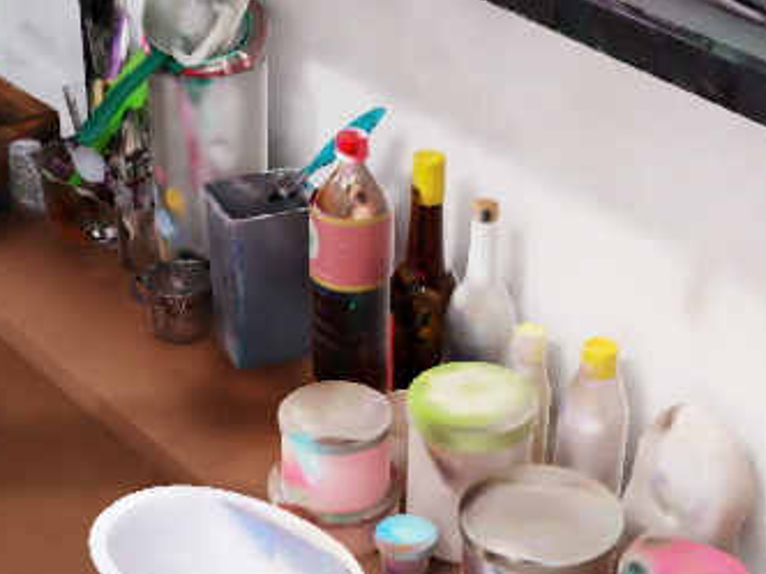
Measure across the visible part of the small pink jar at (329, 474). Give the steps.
True span ≈ 9.4 cm
Opposite edges: (282, 474), (389, 474)
Apparent span = 389 - 282 = 107 px
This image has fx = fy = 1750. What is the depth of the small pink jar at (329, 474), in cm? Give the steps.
Depth = focal length × true span / apparent span = 1750 × 9.4 / 107 = 153.7 cm
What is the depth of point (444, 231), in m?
1.631
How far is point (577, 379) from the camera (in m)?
1.522
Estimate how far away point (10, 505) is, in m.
1.645
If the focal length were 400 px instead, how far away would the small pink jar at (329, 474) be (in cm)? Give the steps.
Depth = focal length × true span / apparent span = 400 × 9.4 / 107 = 35.1 cm
